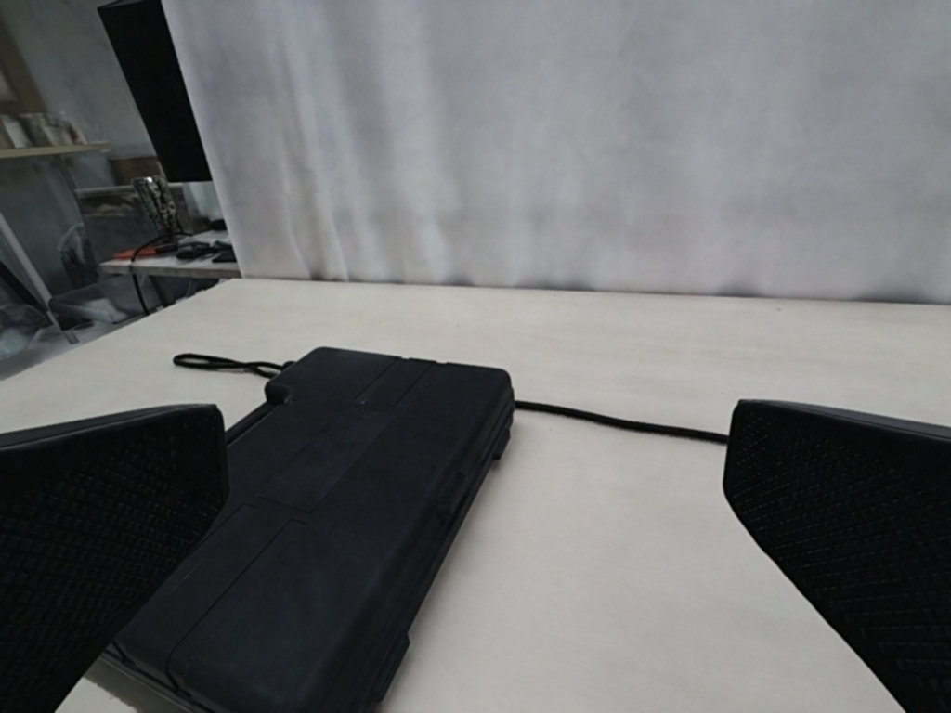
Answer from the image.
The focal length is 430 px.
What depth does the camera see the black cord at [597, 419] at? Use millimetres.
381
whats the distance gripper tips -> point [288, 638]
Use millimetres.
167
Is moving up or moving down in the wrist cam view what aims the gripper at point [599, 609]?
down
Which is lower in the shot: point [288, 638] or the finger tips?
point [288, 638]
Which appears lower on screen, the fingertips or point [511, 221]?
the fingertips
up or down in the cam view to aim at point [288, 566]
down
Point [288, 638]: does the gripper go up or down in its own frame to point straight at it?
down
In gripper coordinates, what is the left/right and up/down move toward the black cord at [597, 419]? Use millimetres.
right 107, then down 95
